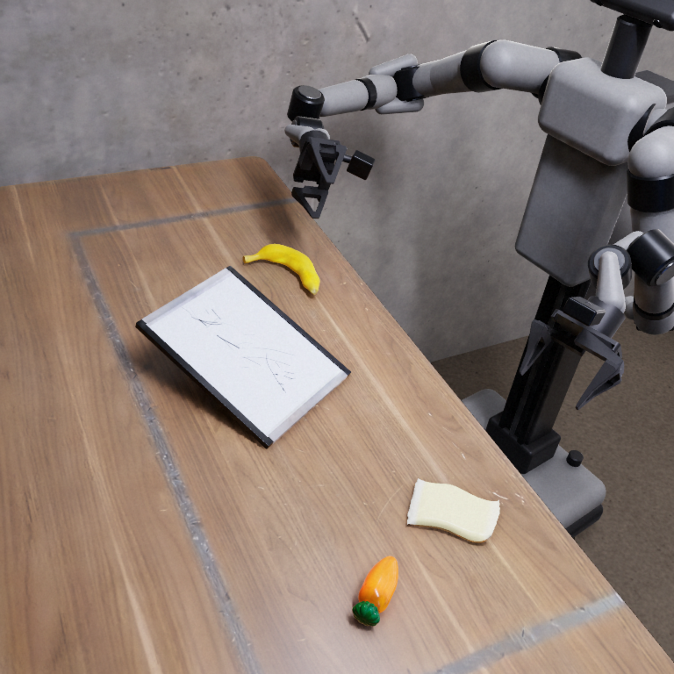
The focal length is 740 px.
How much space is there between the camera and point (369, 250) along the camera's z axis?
2.151 m

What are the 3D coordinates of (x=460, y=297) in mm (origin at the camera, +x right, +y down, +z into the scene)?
(410, -130, 2461)

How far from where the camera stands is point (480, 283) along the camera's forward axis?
8.085 feet

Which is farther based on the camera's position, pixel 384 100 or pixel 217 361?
pixel 384 100

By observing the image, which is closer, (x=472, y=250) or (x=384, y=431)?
(x=384, y=431)

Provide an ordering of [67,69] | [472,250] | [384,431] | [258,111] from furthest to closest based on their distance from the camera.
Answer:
[472,250]
[258,111]
[67,69]
[384,431]

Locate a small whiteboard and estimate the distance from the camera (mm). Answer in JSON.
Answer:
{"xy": [280, 357], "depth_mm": 1175}

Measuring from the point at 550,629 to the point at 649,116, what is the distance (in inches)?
33.63

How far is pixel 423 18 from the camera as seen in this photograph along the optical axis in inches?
70.05

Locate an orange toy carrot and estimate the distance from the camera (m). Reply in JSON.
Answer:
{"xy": [380, 584], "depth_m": 0.881}

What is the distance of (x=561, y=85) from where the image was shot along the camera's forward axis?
1.325 m

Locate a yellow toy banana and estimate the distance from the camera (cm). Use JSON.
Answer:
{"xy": [282, 253], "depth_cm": 142.0}

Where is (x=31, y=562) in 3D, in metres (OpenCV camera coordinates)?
(-0.372, 0.275, 0.900)

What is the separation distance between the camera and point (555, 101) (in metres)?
1.346

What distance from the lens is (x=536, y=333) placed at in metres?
1.049

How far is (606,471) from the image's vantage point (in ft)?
7.476

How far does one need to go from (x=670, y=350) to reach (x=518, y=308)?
644 mm

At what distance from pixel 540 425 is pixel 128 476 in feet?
3.994

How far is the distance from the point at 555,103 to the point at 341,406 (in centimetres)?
68.8

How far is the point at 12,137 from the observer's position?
4.981ft
